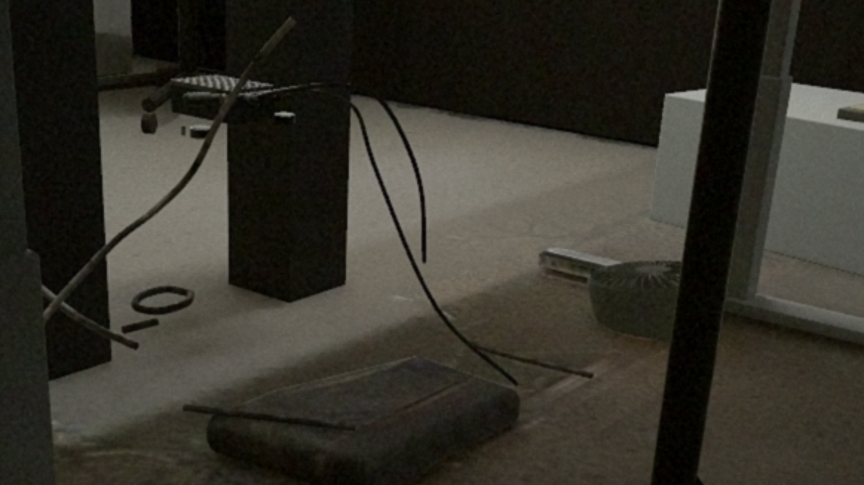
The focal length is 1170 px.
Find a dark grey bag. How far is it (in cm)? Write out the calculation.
Location: (428, 399)
Edges: (246, 463), (519, 397)
Span in the image = √((519 − 246)² + (463 − 397)²) = 281 px
True span ≈ 35.6 cm
Distance from the camera = focal length × true span / span in the image = 1170 × 35.6 / 281 = 148.2 cm
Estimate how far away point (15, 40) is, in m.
1.380
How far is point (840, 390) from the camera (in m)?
1.663
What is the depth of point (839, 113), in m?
2.226
